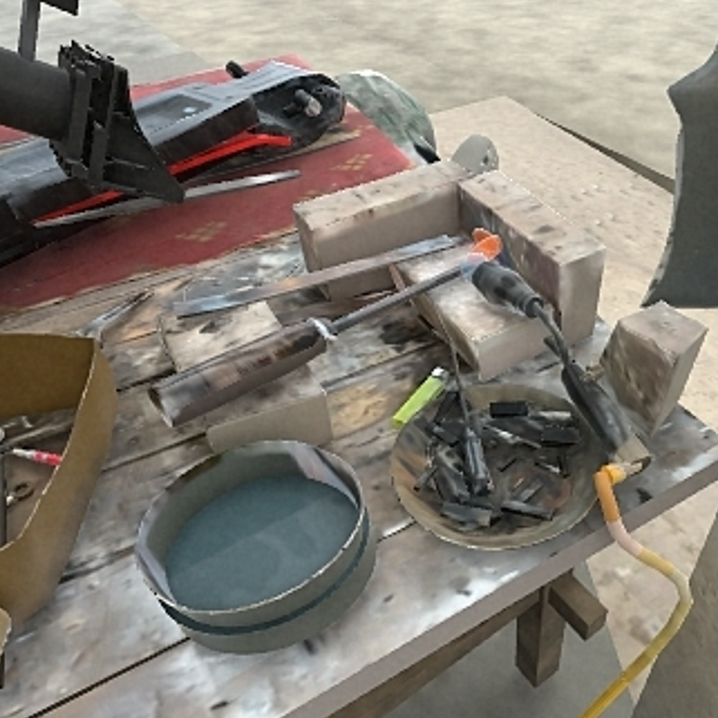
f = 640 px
[request] quick q: point (x=622, y=589) under 700 mm from the cam?
[reply] no
[request] Estimate how far from the lens point (x=665, y=551) is. I need it in mm.
[reply] 1725 mm
[request] What depth would a depth sensor at the camera report for the metal bowl at pixel (x=582, y=490) in mm?
[reply] 479 mm
[request] Can you tell how far point (x=473, y=526) is from the camera in mm?
[reply] 476 mm
